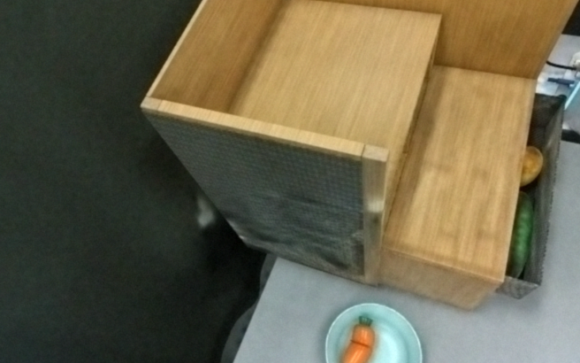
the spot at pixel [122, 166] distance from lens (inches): 19.9
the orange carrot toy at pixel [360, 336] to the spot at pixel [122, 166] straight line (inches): 15.5
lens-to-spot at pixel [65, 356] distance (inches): 21.0
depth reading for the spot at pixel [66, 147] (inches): 16.8
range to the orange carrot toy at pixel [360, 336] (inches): 23.6
